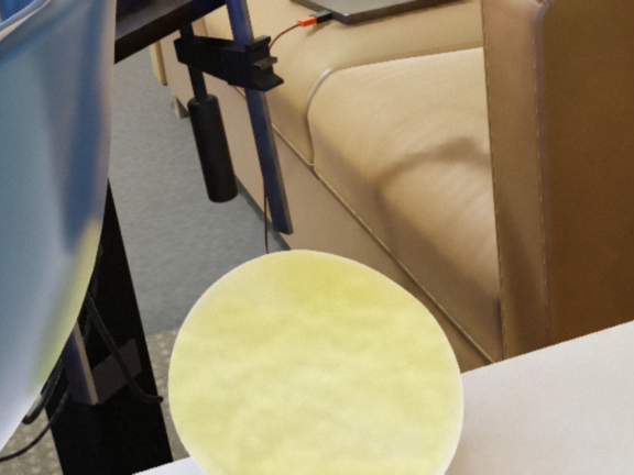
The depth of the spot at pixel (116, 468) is 41 inches.
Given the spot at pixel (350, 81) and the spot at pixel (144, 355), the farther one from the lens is the spot at pixel (350, 81).
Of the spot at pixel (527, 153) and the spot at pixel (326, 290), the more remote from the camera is the spot at pixel (527, 153).
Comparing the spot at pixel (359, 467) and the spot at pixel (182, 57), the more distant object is the spot at pixel (182, 57).
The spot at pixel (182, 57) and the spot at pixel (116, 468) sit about 13 inches from each other.
